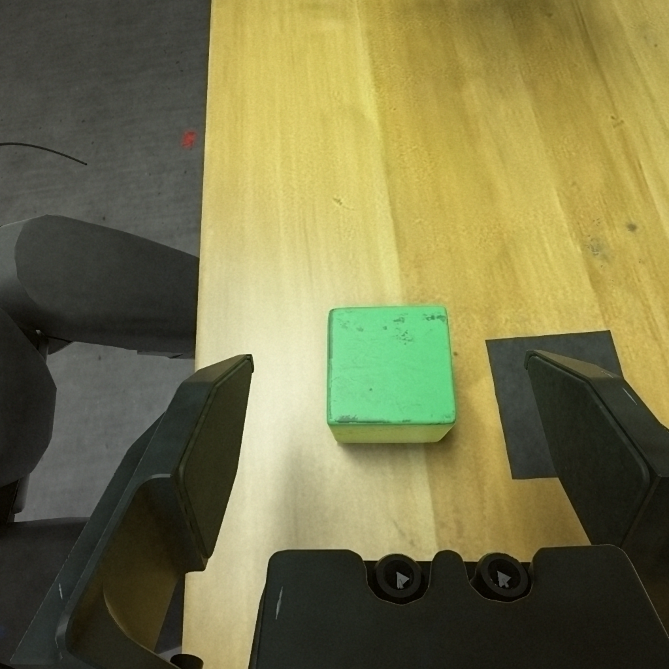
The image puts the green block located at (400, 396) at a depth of 0.14 m.
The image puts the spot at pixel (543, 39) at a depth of 0.25 m.
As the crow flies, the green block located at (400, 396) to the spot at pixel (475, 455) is 0.05 m.
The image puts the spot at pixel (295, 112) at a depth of 0.24 m.
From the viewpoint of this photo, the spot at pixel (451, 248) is 0.21 m away.
